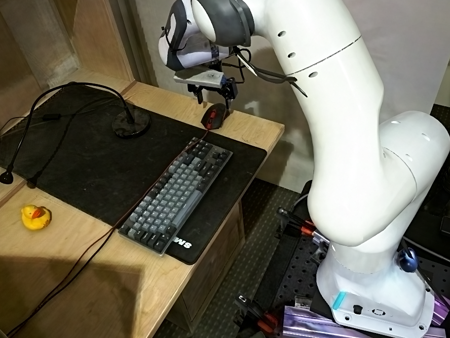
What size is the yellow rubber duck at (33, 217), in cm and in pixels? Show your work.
Actual span ≈ 7.3 cm
Opposite edges: (21, 217), (50, 217)
Apparent span = 50 − 21 = 29 px
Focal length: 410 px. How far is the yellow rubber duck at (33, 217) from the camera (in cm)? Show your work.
Depth = focal length × actual span / apparent span = 410 × 7.3 / 29 = 103.2 cm
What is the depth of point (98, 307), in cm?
89.4
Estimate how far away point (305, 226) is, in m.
0.99
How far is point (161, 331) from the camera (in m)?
1.60
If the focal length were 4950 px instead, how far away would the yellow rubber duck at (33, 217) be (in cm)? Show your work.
Depth = focal length × actual span / apparent span = 4950 × 7.3 / 29 = 1246.0 cm
